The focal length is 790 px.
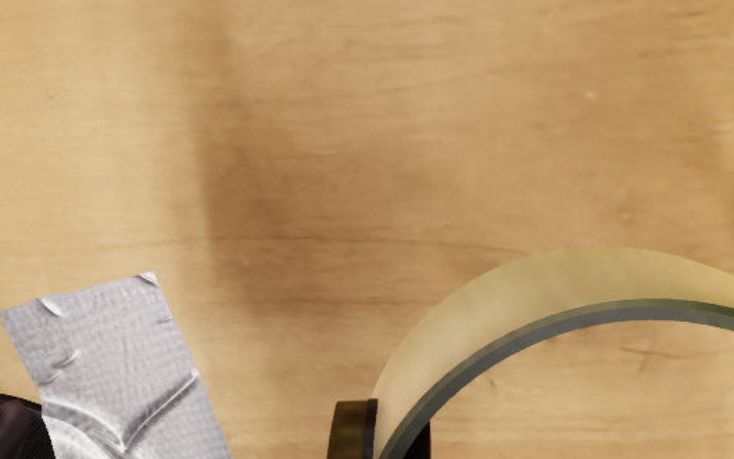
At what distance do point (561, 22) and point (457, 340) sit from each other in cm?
10.9

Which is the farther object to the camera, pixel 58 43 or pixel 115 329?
pixel 115 329

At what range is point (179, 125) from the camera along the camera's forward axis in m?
0.207

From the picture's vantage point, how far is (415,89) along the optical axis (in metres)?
0.199

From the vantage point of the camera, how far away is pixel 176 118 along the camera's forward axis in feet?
0.676

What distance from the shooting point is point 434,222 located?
21.2 centimetres

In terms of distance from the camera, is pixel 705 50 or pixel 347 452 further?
pixel 705 50

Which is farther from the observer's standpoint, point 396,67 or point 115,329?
point 115,329

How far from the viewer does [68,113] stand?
0.680 feet

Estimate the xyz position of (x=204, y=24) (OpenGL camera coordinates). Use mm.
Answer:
(-40, 51, -197)

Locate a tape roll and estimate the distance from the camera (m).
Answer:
(598, 276), 0.109 m

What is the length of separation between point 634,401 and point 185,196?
140mm

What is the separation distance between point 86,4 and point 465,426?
15.5cm

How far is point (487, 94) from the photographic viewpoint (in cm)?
19.9

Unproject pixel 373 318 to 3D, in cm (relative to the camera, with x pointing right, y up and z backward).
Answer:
(0.2, -2.5, -22.3)

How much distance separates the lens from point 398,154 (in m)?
0.206

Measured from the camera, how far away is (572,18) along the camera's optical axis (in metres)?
0.191

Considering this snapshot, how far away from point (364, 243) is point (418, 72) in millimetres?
48
